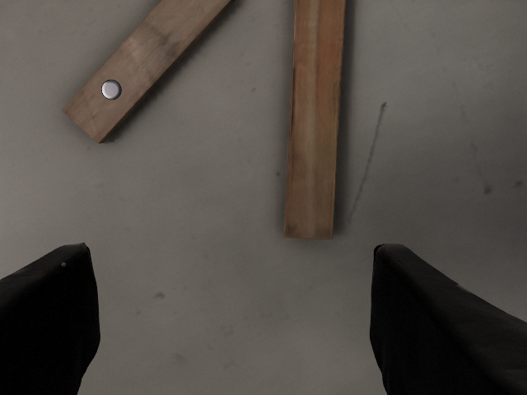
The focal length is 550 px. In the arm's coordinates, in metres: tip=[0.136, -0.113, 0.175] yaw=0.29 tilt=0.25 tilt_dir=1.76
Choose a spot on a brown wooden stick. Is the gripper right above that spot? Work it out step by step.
Brown wooden stick: pixel (320, 53)
Spot straight below the gripper: (241, 212)
Offset right in the image ≈ 0.029 m
Offset up in the image ≈ 0.058 m
Image right, in the arm's axes = (cos(yaw), sin(yaw)) = (cos(0.29), sin(0.29)) = (0.958, 0.286)
Image up, in the arm's axes = (-sin(yaw), cos(yaw)) = (-0.286, 0.958)
Move = offset right * image right + offset up * image up = 0.029 * (0.958, 0.286) + 0.058 * (-0.286, 0.958) = (0.011, 0.064) m
Target = tip + move = (0.136, -0.113) + (0.011, 0.064) = (0.147, -0.049) m
Distance to move = sqrt(0.011^2 + 0.064^2) = 0.065 m
Lined up (within 0.02 m)? 0.065 >= 0.02, so no
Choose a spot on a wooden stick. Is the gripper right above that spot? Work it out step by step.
Wooden stick: pixel (151, 57)
Spot straight below the gripper: (241, 212)
Offset right in the image ≈ -0.031 m
Offset up in the image ≈ 0.057 m
Image right, in the arm's axes = (cos(yaw), sin(yaw)) = (cos(0.29), sin(0.29)) = (0.958, 0.286)
Image up, in the arm's axes = (-sin(yaw), cos(yaw)) = (-0.286, 0.958)
Move = offset right * image right + offset up * image up = -0.031 * (0.958, 0.286) + 0.057 * (-0.286, 0.958) = (-0.046, 0.046) m
Target = tip + move = (0.136, -0.113) + (-0.046, 0.046) = (0.090, -0.067) m
Distance to move = sqrt((-0.046)^2 + 0.046^2) = 0.065 m
Lined up (within 0.02 m)? 0.065 >= 0.02, so no
